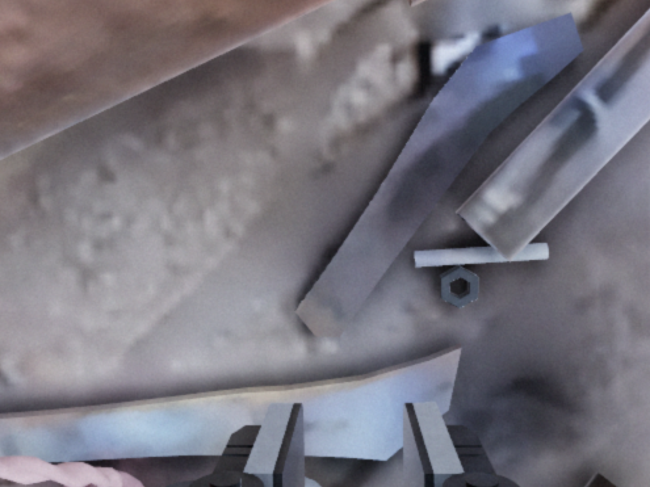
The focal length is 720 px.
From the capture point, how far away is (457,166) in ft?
0.873

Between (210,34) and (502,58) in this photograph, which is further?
(502,58)

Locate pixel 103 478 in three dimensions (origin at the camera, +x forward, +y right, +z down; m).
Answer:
(0.216, -0.066, 0.070)

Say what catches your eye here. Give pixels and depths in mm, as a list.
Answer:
- thin grey rod (458, 257): 270 mm
- dark nut (472, 281): 270 mm
- bent grey bar (416, 168): 267 mm

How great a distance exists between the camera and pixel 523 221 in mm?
246

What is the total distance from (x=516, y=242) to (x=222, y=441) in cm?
13.6

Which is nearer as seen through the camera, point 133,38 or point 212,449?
point 133,38

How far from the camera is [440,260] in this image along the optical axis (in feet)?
0.888

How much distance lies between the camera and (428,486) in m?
0.119

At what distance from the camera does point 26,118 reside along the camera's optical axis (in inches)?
7.32

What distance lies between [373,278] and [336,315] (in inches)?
0.79

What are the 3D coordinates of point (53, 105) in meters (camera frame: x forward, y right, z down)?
(0.185, -0.070, -0.036)

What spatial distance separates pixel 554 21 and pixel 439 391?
0.466 feet

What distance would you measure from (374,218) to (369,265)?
0.018 metres

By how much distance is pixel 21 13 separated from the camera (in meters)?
0.155

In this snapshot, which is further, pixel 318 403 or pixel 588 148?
pixel 318 403

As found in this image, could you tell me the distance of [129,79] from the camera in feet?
0.615

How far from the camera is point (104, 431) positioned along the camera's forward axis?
28.6cm
